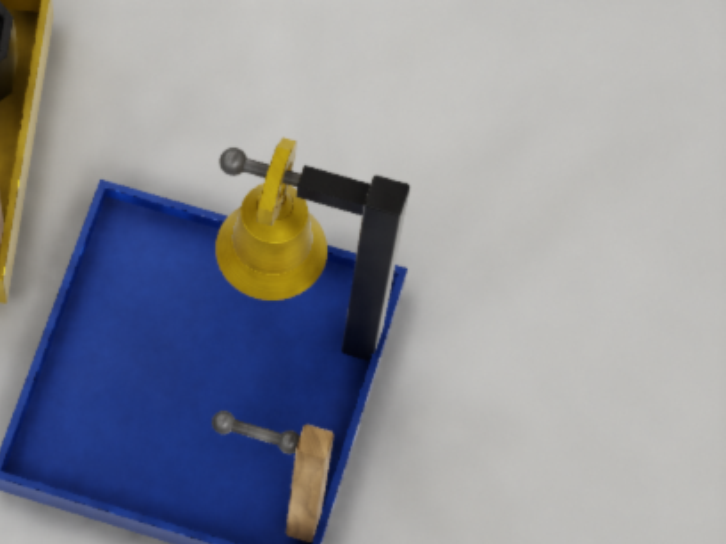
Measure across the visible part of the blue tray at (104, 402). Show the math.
Physical span ~ 11.6 cm
Opposite edges: (59, 291), (370, 389)
Span in the image = sqrt((370 - 59)**2 + (389 - 291)**2) = 326 px
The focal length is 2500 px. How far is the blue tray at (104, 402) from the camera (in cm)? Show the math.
Depth = focal length * physical span / span in the image = 2500 * 11.6 / 326 = 89.0 cm
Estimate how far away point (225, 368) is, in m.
0.888
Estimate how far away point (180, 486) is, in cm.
87.1
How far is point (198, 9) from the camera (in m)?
0.952
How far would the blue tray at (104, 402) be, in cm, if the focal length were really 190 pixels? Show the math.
Depth = focal length * physical span / span in the image = 190 * 11.6 / 326 = 6.8 cm
